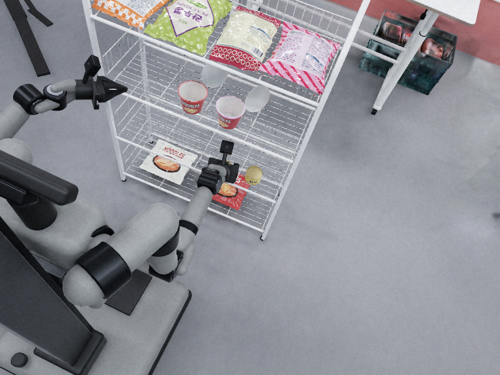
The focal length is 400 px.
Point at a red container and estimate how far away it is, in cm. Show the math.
Position in the image: (193, 92)
Edge pixels: (192, 80), (192, 114)
Apparent size = 114 - 80 = 34 px
Real size ≈ 10.7 cm
Distance = focal length · real size / apparent size = 400 · 10.7 / 34 = 125.9 cm
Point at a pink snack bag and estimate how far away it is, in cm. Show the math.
Position in the image: (305, 62)
Edge pixels: (275, 46), (327, 67)
Apparent size = √((327 - 275)² + (67 - 46)²) = 56 px
Real size ≈ 15.3 cm
Distance = focal length · real size / apparent size = 400 · 15.3 / 56 = 109.3 cm
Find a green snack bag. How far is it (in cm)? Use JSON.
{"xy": [185, 26], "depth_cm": 107.1}
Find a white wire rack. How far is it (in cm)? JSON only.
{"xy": [301, 150], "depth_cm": 120.0}
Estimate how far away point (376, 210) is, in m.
1.94
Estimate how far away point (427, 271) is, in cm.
180.8
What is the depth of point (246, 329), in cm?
155.3
